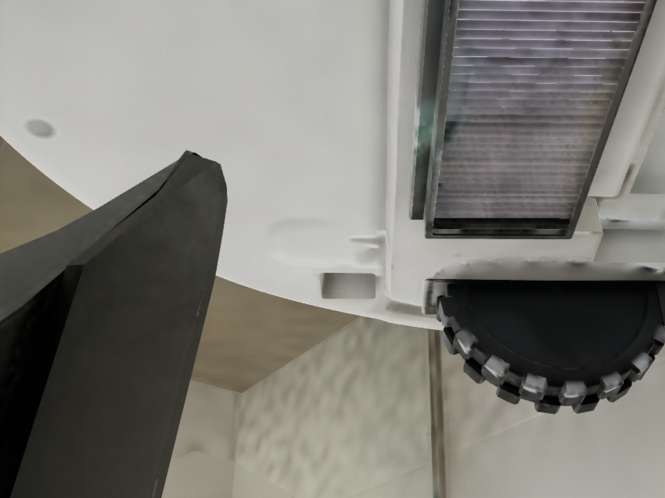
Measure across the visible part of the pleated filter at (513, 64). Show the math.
True size ≈ 4.5 cm
Edge pixels: (418, 58), (631, 73)
Size in pixels = √((631 − 418)² + (73 − 58)²) = 214 px
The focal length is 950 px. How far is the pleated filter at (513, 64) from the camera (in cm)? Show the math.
Depth = focal length × true size ÷ size in pixels = 950 × 4.5 ÷ 214 = 20.0 cm
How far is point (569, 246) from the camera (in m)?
0.280
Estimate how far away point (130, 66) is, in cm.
23.0
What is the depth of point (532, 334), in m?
0.291
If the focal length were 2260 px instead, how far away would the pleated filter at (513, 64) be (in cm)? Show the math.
Depth = focal length × true size ÷ size in pixels = 2260 × 4.5 ÷ 214 = 47.5 cm
